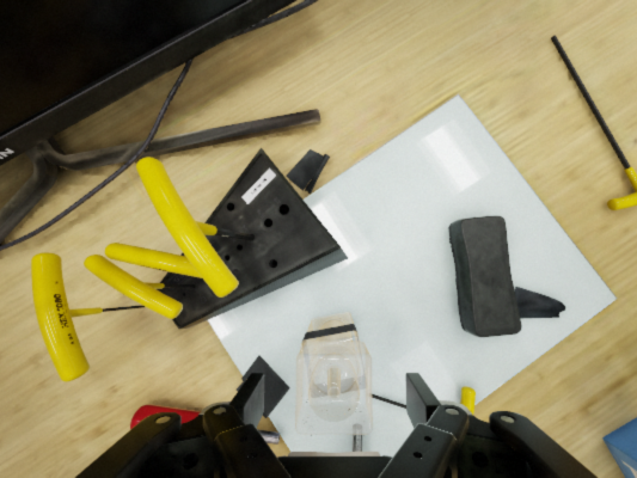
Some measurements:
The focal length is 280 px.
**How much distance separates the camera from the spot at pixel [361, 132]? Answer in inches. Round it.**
13 inches.

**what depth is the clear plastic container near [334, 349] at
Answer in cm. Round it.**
18 centimeters.

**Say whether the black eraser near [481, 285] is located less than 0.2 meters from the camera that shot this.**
No.

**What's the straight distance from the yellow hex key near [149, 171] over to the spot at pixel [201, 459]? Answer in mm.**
157 millimeters.

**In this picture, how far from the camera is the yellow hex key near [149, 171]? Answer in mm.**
180 millimeters.

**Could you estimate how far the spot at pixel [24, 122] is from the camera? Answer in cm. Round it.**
26 centimeters.

